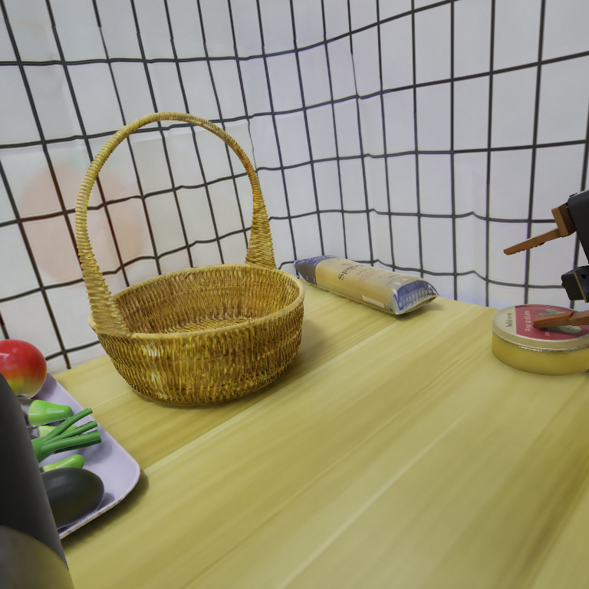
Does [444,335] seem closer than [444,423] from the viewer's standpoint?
No

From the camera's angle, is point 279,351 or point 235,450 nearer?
point 235,450

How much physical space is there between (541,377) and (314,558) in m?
0.29

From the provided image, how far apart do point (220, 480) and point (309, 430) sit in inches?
3.54

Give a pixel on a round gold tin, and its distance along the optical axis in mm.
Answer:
[519, 360], 450 mm

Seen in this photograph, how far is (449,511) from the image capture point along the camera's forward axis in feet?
0.99

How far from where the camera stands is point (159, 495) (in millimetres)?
346

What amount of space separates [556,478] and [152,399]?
0.38 meters

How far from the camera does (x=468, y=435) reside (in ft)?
1.22

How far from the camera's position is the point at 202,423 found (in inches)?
16.92

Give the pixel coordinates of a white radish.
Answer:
[60, 439]

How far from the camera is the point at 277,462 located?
0.37m

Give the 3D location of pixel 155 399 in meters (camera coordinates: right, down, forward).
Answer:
(-0.148, 0.112, 0.474)

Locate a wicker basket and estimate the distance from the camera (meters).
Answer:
(258, 334), 0.438 meters

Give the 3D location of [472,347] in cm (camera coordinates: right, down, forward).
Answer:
(20.4, 6.1, 51.1)

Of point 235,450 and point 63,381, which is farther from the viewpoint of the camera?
point 63,381

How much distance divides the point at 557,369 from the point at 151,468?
38.9 cm

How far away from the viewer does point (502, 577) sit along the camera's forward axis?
10.02 inches

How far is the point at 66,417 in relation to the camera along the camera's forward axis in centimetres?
45.1

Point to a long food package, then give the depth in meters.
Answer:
[343,283], 0.691 meters

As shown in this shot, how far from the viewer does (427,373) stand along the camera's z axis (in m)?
0.47
